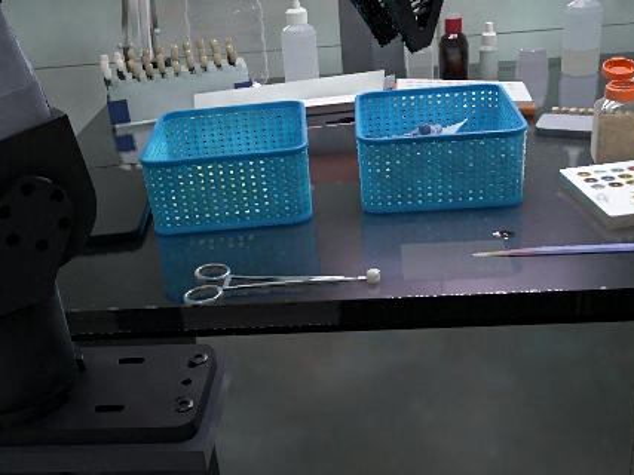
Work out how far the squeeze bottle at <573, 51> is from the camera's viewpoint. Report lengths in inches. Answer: about 35.5 inches
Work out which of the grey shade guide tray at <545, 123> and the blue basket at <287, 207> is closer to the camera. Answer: the blue basket
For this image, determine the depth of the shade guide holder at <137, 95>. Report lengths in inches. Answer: about 34.4 inches
